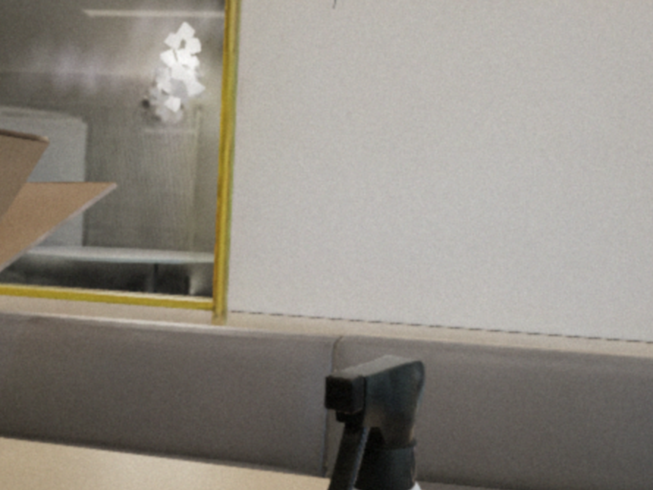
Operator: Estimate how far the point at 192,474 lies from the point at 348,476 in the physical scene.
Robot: Between the point at 348,476 and the point at 192,474, the distance is 56.3cm.
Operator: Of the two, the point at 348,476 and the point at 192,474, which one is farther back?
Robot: Between the point at 348,476 and the point at 192,474, the more distant from the lens is the point at 192,474.
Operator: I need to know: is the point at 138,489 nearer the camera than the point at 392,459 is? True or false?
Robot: false
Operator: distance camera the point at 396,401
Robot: The distance between the camera and the point at 396,401 comes out to 28.1cm.
